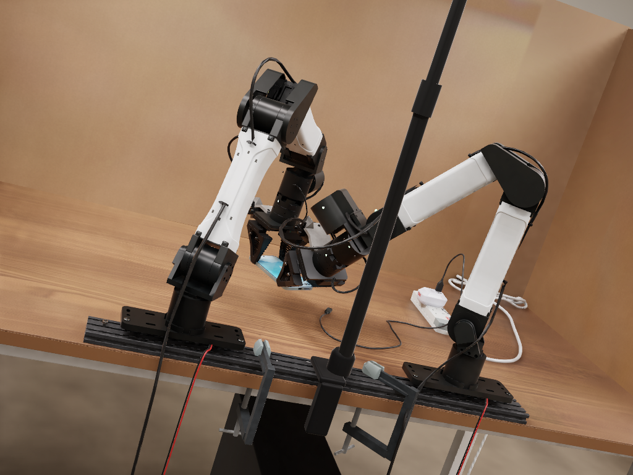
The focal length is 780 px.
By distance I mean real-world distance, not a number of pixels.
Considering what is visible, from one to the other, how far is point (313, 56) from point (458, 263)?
2.338ft

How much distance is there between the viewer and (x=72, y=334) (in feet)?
3.997

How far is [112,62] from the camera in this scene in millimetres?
1834

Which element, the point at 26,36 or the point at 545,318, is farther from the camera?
the point at 545,318

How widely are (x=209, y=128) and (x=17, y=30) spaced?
0.485 meters

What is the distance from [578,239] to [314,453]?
3.003 feet

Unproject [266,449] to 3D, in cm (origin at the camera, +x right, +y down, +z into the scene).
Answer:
(-10.9, 46.1, 169.5)

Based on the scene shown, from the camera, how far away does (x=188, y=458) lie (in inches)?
92.07

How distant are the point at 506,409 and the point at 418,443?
1.546 m

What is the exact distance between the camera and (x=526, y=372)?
5.587 feet

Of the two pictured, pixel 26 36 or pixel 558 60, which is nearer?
pixel 26 36

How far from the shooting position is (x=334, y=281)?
4.862 ft

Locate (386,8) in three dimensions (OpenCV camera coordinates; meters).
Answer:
(0.174, -0.567, 1.934)

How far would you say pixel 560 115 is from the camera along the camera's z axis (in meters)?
2.125

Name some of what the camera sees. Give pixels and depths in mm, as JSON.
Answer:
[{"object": "white charger adapter", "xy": [426, 294], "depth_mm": 1852}]

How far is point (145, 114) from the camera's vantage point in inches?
74.33

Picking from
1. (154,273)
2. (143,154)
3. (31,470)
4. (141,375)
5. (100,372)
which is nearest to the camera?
(141,375)

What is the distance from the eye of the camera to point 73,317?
1279 millimetres
